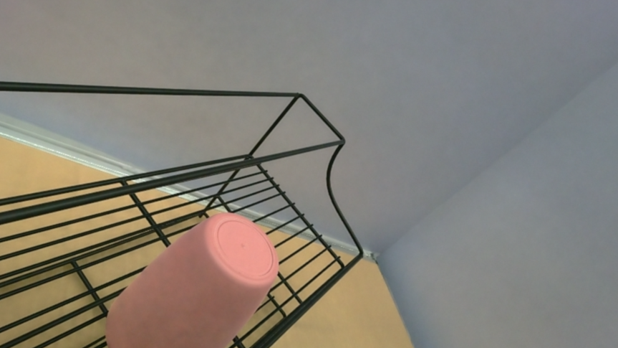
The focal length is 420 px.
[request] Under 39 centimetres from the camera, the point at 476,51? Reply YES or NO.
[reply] NO
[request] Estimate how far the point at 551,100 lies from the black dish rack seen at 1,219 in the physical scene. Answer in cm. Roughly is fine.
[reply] It comes to 79 centimetres.
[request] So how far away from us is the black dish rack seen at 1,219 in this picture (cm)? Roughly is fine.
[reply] Maybe 16 centimetres.
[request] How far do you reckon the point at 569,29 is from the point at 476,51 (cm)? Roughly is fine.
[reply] Roughly 14 centimetres in a straight line.
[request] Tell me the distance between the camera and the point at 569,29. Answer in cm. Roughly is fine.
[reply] Roughly 64 centimetres.
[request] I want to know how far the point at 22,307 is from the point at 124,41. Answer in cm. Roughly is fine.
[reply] Around 31 centimetres, point to point.
